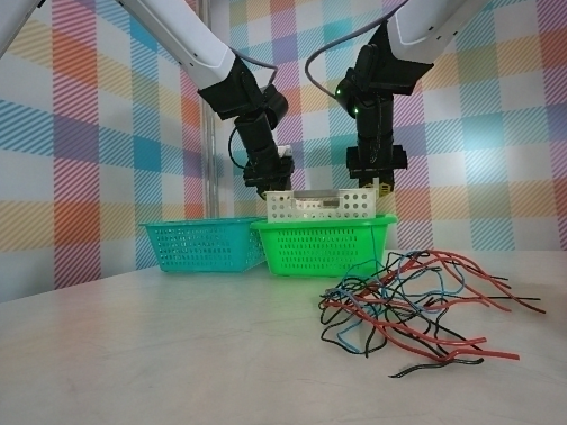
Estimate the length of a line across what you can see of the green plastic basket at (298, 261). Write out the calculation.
Real span ~ 20.6 cm
Opposite edges: (264, 251), (384, 244)
Apparent span = sqrt((384 - 264)**2 + (251 - 244)**2) = 120 px
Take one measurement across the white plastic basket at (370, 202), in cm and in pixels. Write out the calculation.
Real span ~ 19.5 cm
Opposite edges: (266, 207), (375, 202)
Apparent span = sqrt((375 - 266)**2 + (207 - 202)**2) = 109 px
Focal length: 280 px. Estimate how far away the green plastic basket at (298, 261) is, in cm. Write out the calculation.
Distance from the camera = focal length * real span / apparent span = 280 * 20.6 / 120 = 48.1 cm
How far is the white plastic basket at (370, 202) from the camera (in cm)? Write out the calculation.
Distance from the camera = focal length * real span / apparent span = 280 * 19.5 / 109 = 50.1 cm
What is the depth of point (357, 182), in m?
0.81
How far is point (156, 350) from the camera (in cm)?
24.5
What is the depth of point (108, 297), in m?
0.42
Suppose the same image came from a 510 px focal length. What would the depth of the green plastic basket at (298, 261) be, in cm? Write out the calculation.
Distance from the camera = focal length * real span / apparent span = 510 * 20.6 / 120 = 87.5 cm
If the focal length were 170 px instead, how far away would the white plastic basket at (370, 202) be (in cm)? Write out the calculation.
Distance from the camera = focal length * real span / apparent span = 170 * 19.5 / 109 = 30.4 cm
